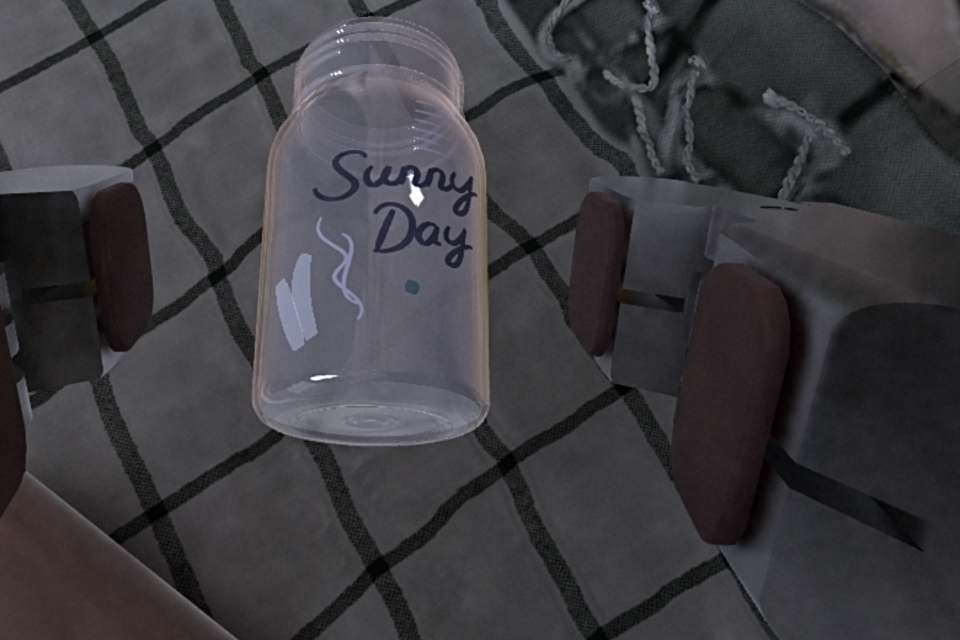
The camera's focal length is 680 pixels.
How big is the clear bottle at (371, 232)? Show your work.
Physical span ≈ 13.2 cm
Opposite edges: (371, 17), (371, 445)
Span in the image = 445 - 17 = 428 px
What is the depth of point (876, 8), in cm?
23.7
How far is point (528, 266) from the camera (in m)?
0.26
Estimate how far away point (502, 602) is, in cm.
21.9
